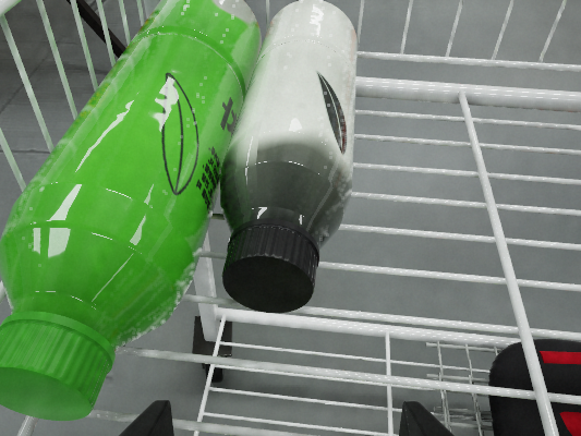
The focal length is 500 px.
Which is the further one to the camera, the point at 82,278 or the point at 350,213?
the point at 350,213

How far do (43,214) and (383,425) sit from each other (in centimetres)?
47.9

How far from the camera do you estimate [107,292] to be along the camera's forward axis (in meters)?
0.140

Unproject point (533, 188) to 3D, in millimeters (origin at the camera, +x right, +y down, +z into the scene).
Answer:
(389, -48, 808)

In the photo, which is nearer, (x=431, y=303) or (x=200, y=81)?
(x=200, y=81)

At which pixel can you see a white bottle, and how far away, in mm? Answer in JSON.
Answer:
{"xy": [302, 162], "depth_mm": 175}

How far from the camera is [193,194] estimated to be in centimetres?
16.9

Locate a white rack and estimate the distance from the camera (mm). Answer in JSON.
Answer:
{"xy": [212, 346], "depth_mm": 528}

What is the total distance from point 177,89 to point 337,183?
70 mm

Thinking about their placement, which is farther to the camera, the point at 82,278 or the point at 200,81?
the point at 200,81

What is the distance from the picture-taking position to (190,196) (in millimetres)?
167

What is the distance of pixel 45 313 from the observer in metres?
0.131

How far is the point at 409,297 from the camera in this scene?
2.133 ft

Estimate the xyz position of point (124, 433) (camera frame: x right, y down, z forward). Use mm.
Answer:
(-28, 36, 85)

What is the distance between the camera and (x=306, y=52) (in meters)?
0.226

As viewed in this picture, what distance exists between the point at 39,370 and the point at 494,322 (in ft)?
1.973

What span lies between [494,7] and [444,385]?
138.2 centimetres

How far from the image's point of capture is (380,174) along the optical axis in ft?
2.701

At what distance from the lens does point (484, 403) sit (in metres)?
0.551
